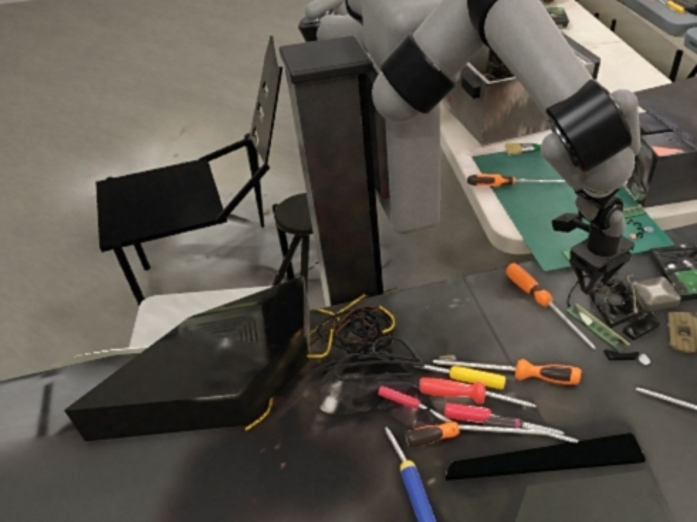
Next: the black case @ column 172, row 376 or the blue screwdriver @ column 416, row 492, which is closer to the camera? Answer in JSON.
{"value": "blue screwdriver"}
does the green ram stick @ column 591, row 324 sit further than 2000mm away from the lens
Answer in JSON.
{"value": false}
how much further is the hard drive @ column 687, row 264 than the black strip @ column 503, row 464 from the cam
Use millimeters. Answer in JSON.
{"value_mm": 280}
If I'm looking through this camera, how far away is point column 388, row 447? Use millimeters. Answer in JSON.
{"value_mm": 1002}
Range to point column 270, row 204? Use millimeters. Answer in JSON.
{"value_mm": 2816}
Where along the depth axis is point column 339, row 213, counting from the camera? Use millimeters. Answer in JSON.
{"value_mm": 1132}
